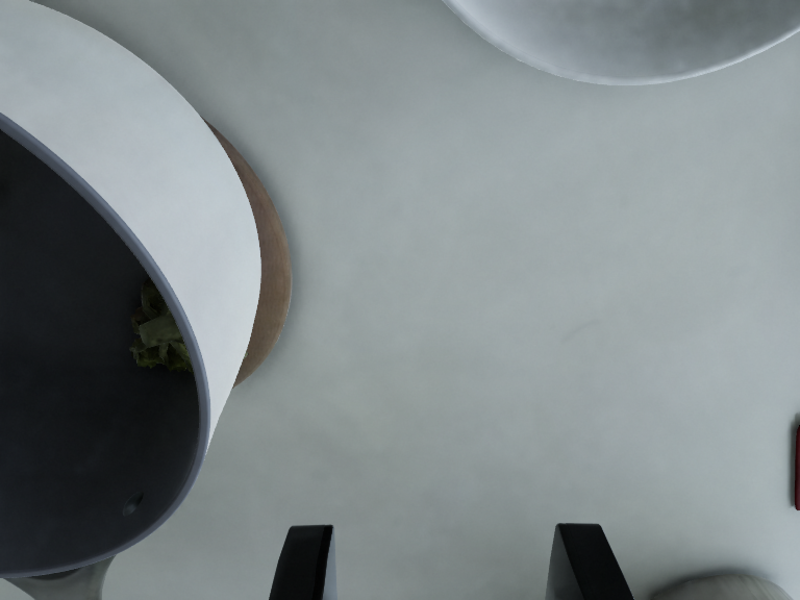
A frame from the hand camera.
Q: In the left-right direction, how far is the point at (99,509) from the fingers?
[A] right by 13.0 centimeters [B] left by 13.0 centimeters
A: [B] left by 13.0 centimeters
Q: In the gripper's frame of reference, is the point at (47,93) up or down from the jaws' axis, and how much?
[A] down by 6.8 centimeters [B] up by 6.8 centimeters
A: [B] up by 6.8 centimeters
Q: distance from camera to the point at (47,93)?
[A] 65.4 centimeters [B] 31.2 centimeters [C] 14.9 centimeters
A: [C] 14.9 centimeters
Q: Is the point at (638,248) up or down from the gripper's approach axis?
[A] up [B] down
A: [B] down
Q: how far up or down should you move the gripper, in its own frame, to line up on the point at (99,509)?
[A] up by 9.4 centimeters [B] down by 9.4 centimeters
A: [B] down by 9.4 centimeters
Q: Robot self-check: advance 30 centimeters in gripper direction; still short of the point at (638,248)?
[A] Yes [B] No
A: [B] No
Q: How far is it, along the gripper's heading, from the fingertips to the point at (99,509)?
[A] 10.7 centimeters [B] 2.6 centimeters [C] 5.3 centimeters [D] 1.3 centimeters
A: [A] 10.7 centimeters
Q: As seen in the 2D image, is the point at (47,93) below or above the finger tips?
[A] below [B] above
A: [B] above
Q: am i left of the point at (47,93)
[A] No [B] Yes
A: [A] No
